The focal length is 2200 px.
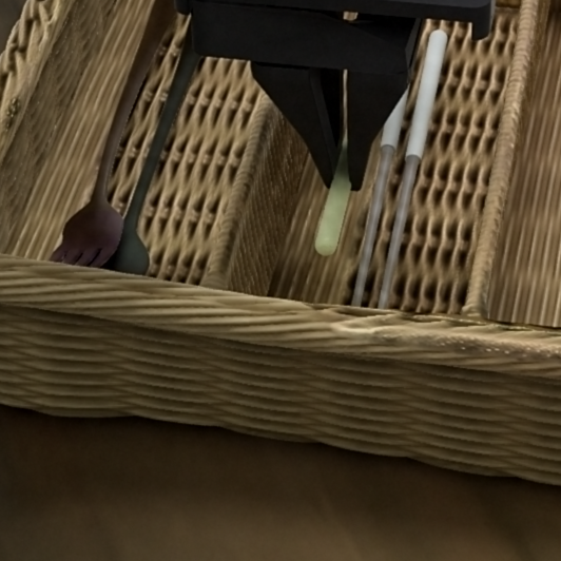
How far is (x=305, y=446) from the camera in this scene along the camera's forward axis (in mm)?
757

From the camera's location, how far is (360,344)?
2.284ft

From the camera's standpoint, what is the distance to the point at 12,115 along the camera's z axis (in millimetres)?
796

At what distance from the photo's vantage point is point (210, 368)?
0.73m

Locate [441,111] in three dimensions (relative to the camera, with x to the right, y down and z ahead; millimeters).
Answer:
(64, -68, 879)

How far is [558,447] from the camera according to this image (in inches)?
28.28

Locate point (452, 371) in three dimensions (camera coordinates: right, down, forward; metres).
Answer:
(0.055, 0.029, 0.703)

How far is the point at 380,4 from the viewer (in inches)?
27.05

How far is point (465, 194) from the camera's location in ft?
2.76

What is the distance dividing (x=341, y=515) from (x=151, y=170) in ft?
0.59

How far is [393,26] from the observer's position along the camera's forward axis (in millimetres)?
704

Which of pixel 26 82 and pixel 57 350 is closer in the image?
pixel 57 350

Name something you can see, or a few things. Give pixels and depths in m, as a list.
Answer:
- purple fork [104,229]: 0.823 m
- white-handled chopstick [424,104]: 0.866 m
- cream-handled chopstick [337,200]: 0.758 m

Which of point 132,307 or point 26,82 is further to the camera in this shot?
point 26,82

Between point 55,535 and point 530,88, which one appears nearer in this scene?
point 55,535

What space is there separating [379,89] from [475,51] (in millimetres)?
205

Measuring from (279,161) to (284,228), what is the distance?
0.03 m

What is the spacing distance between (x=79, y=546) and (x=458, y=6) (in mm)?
217
